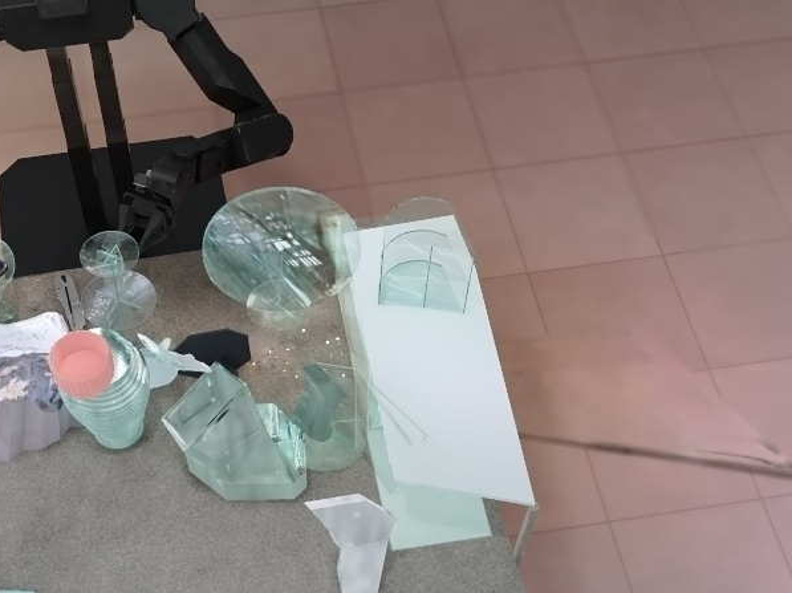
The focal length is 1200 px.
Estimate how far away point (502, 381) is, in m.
2.058
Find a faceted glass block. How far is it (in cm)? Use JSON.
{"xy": [219, 406], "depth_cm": 210.6}
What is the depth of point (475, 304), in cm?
214.3
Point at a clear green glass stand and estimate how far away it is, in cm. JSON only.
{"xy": [121, 292], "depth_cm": 236.3}
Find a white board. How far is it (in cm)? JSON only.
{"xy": [461, 390], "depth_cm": 204.9}
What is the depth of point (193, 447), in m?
1.992
